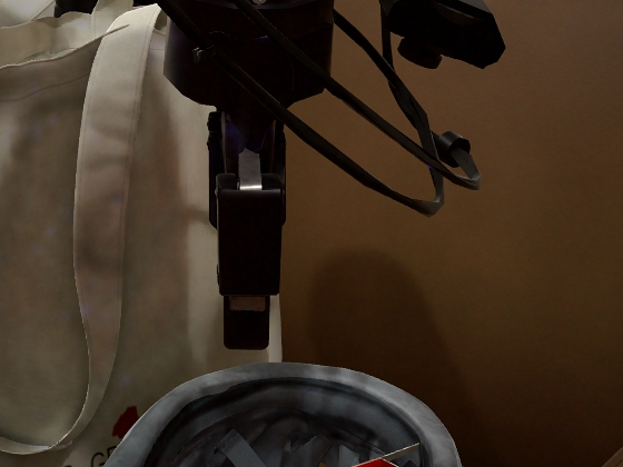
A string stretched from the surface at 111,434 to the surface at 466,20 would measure 43 cm.
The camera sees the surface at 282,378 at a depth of 76 cm.
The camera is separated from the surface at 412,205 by 49 cm.
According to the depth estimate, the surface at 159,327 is 80 cm from the camera.
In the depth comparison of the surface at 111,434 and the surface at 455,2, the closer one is the surface at 455,2.
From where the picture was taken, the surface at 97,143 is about 72 cm away.
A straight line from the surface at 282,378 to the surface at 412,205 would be 29 cm long.
